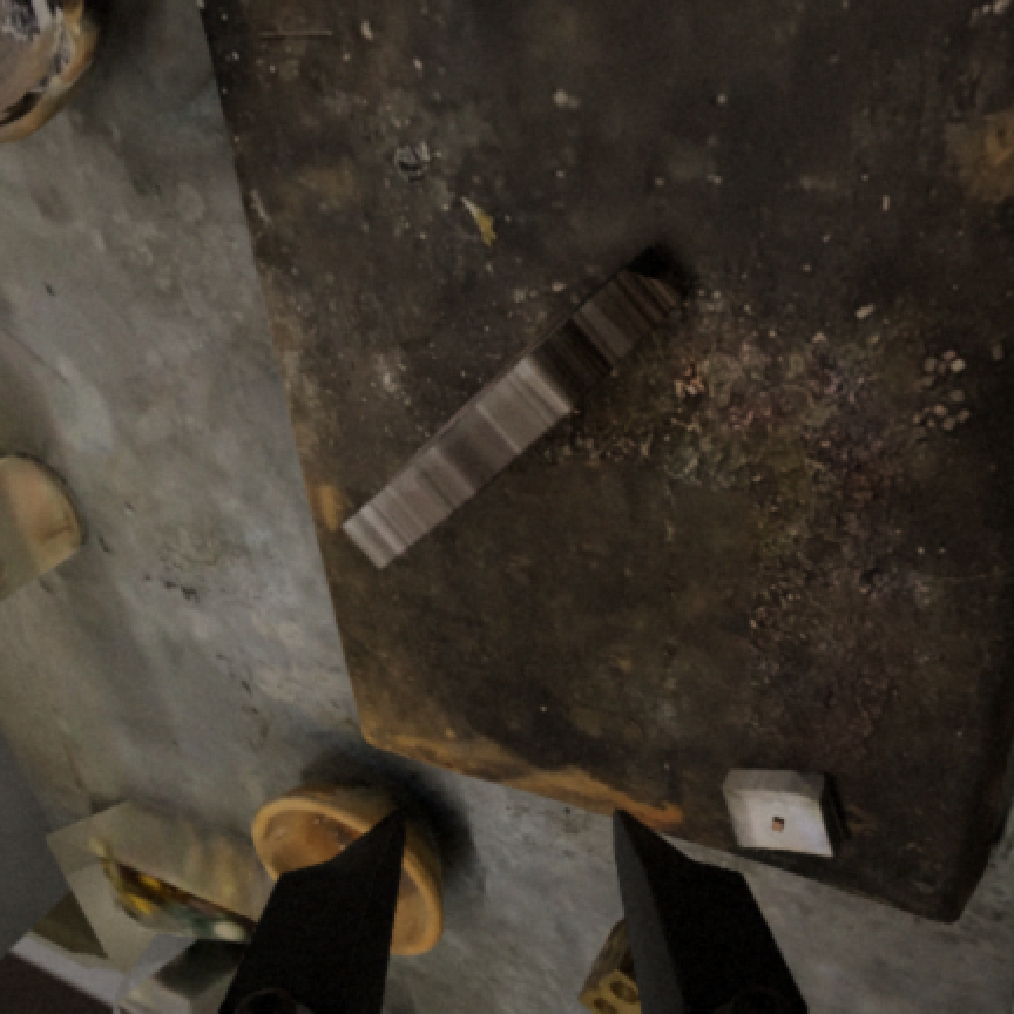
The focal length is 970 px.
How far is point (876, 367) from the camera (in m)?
0.209
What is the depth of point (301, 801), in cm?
39.9
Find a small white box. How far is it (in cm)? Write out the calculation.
Pixel: (766, 794)
Edge pixels: (730, 813), (835, 813)
Size in pixels = 835 - 730 = 105 px
Actual size ~ 3.0 cm
Distance from the camera = focal length * actual size / size in pixels = 970 * 3.0 / 105 = 27.7 cm
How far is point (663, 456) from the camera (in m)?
0.247
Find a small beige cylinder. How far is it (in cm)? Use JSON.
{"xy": [3, 501], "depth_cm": 41.1}
